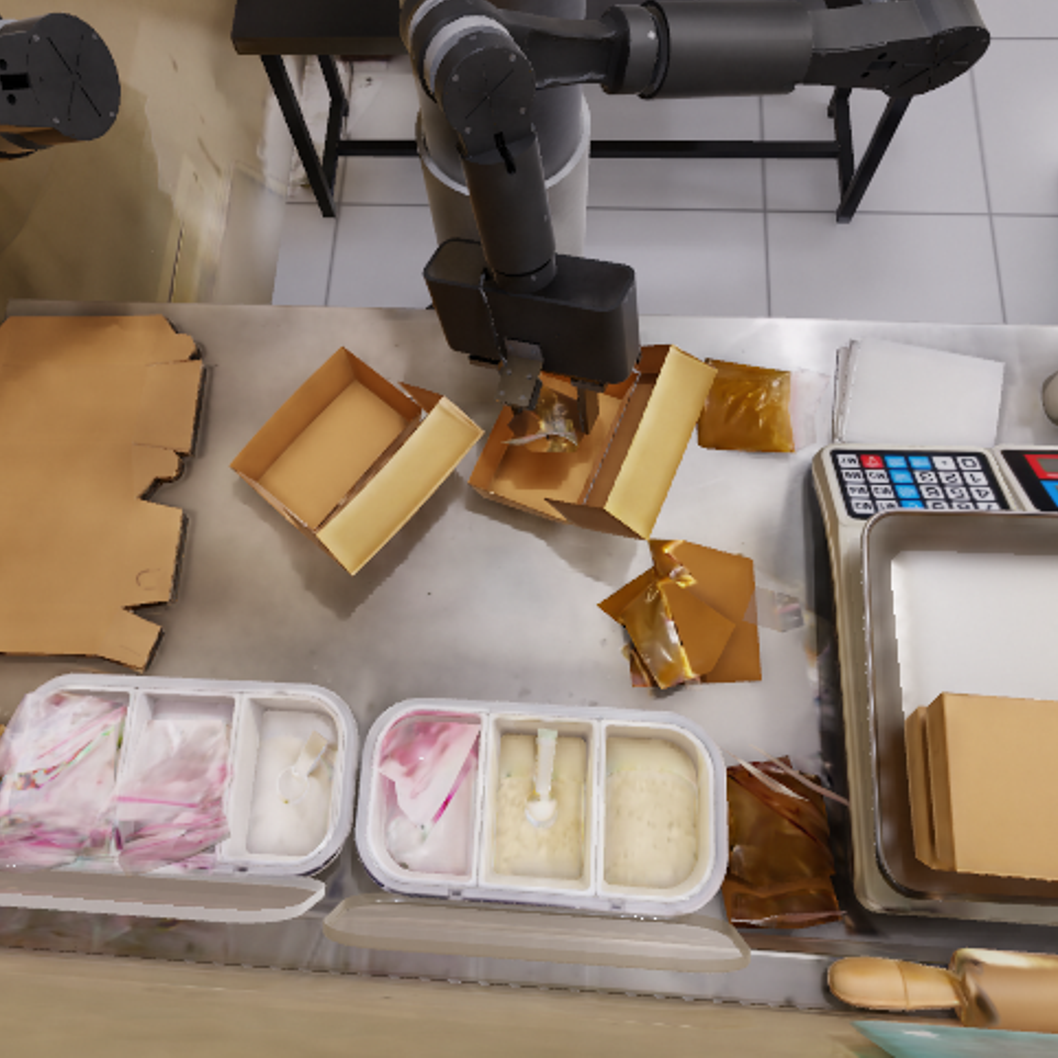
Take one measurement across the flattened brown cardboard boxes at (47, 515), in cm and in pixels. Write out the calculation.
True span: about 30.1 cm
Endpoints: (29, 651), (74, 316)
Apparent span = sqrt((74 - 29)^2 + (651 - 316)^2) = 338 px
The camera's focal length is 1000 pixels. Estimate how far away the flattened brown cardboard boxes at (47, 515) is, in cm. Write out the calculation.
Depth = focal length * true span / apparent span = 1000 * 30.1 / 338 = 89.1 cm
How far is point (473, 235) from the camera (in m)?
1.063
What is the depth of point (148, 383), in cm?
88.7
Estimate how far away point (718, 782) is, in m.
0.684
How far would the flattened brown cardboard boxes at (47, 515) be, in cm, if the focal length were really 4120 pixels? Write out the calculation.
Depth = focal length * true span / apparent span = 4120 * 30.1 / 338 = 366.9 cm
